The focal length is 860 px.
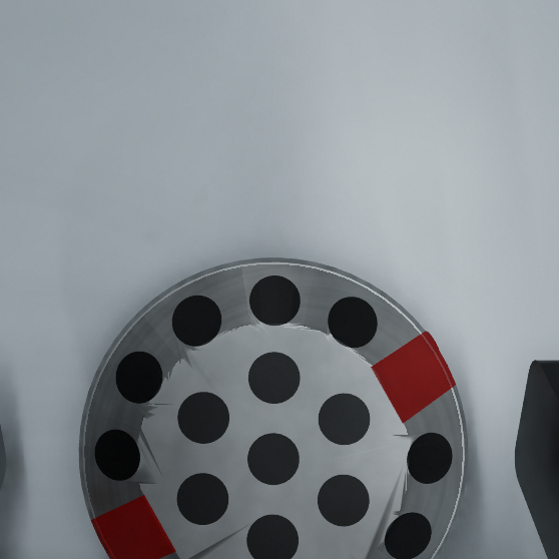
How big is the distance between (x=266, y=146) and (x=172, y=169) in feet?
0.062

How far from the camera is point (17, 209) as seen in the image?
16.8 cm

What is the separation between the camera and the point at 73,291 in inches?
6.57

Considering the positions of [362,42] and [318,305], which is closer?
[318,305]

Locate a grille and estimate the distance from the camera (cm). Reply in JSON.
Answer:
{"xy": [243, 463], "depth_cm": 13.1}

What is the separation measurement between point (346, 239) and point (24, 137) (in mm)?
66

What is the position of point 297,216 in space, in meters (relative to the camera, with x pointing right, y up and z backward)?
(0.003, 0.012, -0.168)

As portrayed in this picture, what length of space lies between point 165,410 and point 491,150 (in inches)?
3.29

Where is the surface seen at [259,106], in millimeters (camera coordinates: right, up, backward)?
(-4, 34, -169)

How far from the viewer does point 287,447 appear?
13.1 centimetres

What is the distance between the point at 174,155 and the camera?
16.8 centimetres

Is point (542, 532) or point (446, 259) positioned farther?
point (446, 259)

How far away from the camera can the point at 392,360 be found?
13.3 centimetres

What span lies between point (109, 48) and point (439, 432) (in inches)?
3.82

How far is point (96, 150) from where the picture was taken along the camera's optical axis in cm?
16.8

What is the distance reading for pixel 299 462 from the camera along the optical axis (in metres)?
0.131

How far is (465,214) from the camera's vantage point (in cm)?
16.8
